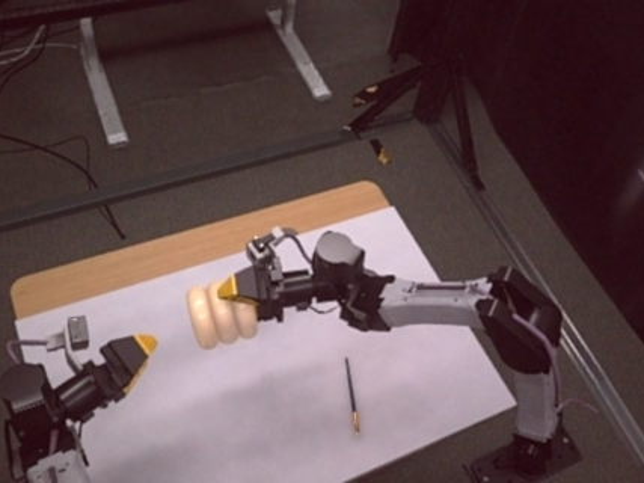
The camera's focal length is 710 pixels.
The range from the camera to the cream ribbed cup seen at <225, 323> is 109 cm.
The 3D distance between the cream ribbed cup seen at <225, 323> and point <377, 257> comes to 49 cm.
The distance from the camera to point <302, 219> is 154 cm.
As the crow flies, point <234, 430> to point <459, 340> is 47 cm.
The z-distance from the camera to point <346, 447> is 125 cm.
